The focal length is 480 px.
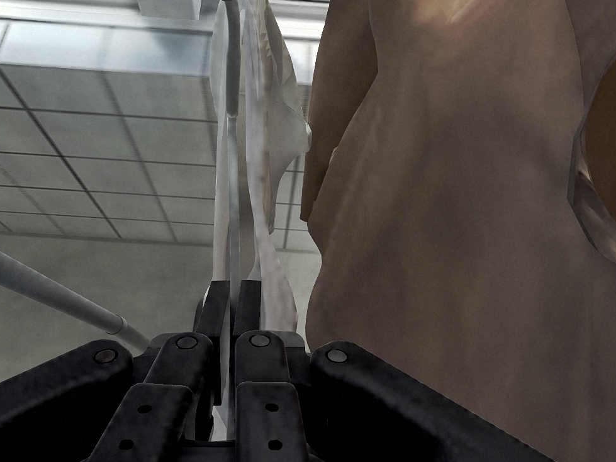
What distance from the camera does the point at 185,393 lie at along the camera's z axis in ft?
0.303

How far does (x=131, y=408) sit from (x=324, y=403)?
4.4 centimetres

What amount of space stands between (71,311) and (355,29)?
38.3cm

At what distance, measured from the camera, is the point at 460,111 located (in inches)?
7.30

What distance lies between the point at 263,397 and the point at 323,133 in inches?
20.86

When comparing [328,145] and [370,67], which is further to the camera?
[328,145]

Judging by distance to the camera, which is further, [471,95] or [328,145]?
[328,145]

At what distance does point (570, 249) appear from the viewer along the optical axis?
0.451ft

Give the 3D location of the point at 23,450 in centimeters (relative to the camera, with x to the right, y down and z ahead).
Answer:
(-5.6, 4.3, 9.4)

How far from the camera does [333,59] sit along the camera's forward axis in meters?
0.490

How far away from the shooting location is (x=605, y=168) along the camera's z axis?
197 millimetres

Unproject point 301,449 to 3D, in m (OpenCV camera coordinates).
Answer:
(-0.001, 0.036, 0.080)

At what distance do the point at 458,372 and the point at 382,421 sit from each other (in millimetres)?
97

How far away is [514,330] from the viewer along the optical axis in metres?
0.159

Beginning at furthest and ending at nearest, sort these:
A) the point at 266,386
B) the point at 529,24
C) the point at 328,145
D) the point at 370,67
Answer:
the point at 328,145
the point at 370,67
the point at 529,24
the point at 266,386

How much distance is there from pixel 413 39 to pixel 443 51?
0.044 meters

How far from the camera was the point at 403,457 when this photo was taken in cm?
9.9

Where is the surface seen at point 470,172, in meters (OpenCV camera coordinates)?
(0.060, -0.022, 0.182)

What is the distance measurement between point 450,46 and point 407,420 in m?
0.151

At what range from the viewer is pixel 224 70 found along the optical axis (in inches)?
9.98

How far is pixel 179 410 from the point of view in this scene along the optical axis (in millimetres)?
88

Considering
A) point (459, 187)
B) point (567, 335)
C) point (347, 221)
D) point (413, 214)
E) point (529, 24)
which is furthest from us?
point (347, 221)

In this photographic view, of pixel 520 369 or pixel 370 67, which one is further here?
pixel 370 67
